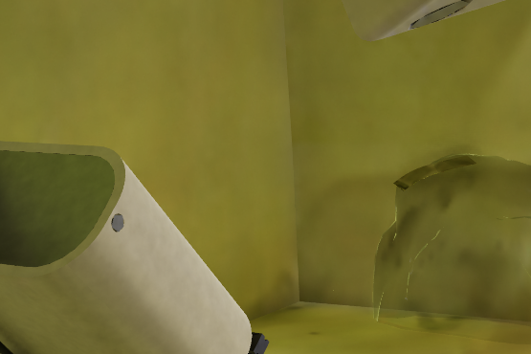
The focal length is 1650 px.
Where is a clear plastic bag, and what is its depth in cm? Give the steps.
Location: (449, 276)
Edges: (490, 340), (506, 159)
Size in the image = sqrt((506 - 490)**2 + (340 - 159)**2) = 182 px
Physical size ~ 9.5 cm
Distance = focal length * physical size / size in the image = 1650 * 9.5 / 182 = 86.1 cm
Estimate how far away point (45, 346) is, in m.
0.524
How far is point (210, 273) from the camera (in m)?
0.522
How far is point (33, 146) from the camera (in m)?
0.511
